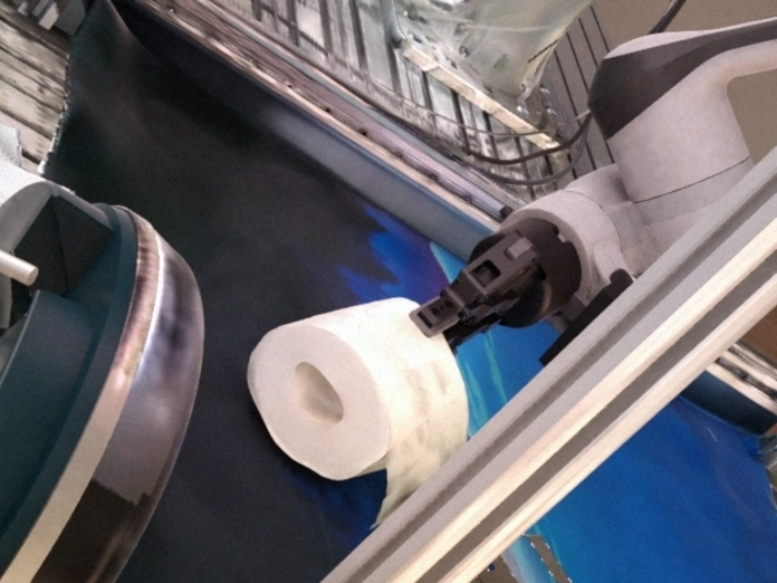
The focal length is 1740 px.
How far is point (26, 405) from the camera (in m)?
0.640
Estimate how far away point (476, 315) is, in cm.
123.6
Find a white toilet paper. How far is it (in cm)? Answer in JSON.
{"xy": [322, 412], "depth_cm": 116.0}
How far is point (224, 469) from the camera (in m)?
1.115
